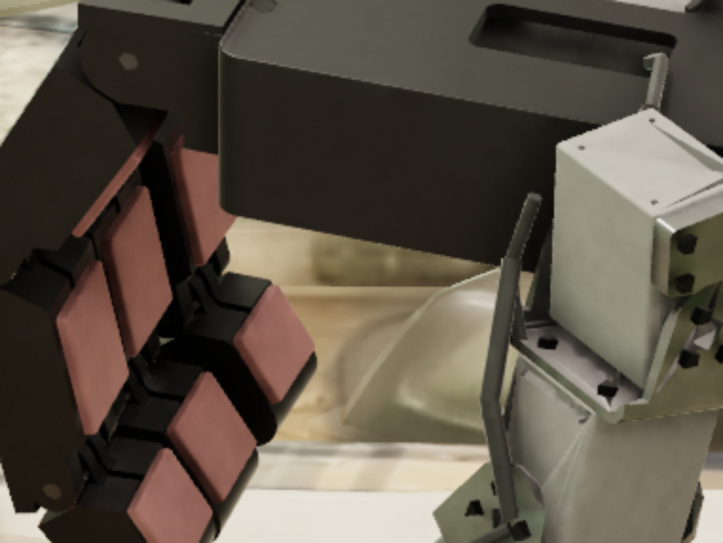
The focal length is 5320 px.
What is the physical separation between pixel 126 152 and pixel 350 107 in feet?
0.181

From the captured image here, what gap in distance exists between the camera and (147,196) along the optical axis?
44.94 inches

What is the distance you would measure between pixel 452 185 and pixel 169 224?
13.4 cm

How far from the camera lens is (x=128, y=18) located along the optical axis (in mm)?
1047

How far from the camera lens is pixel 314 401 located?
1.426 meters

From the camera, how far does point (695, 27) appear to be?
1047mm

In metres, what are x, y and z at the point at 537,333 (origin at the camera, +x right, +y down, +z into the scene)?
(0.034, 0.012, 1.017)

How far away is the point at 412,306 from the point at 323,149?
44.4 cm

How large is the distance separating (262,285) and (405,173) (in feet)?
0.504

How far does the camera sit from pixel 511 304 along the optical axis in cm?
101.1

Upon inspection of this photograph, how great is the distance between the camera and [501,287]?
3.319 feet

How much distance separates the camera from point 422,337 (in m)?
1.392

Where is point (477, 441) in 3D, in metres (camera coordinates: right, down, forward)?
(0.030, 0.044, 1.383)

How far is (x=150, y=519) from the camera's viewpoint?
3.677ft

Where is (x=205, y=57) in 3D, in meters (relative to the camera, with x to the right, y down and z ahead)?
(-0.031, -0.042, 1.046)

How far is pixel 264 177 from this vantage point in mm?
1049
